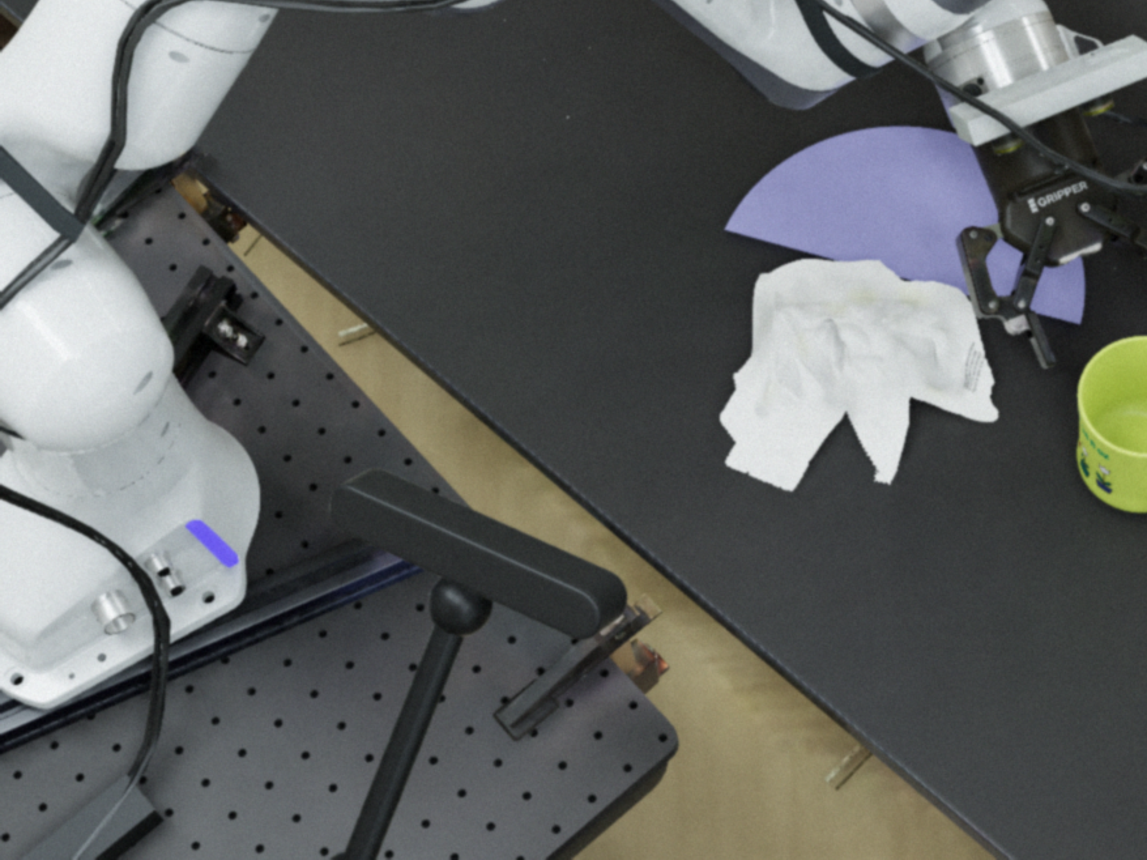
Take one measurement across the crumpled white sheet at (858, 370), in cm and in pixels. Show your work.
Physical span: about 17.4 cm
Opposite edges: (734, 379), (987, 362)
Span in pixels = sqrt((987 - 734)^2 + (379 - 362)^2) = 254 px
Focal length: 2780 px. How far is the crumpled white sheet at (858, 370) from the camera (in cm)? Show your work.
Distance = focal length * physical span / span in pixels = 2780 * 17.4 / 254 = 190.4 cm
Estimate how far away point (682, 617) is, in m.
2.640
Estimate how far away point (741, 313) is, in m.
1.950
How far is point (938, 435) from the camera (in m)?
1.891
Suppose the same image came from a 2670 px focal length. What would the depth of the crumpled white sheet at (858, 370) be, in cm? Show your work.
Distance = focal length * physical span / span in pixels = 2670 * 17.4 / 254 = 182.9 cm
